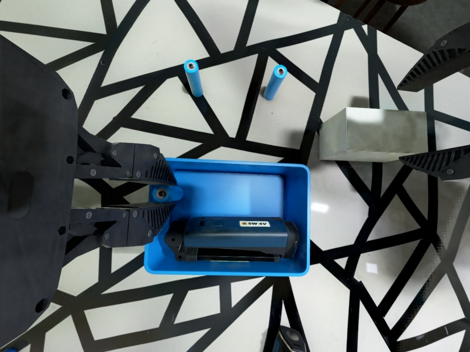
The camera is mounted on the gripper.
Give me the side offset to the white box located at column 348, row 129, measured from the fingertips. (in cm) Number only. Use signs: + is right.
21.7
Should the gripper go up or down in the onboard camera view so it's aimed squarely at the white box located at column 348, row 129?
up
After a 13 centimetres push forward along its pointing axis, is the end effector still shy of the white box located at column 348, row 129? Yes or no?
No
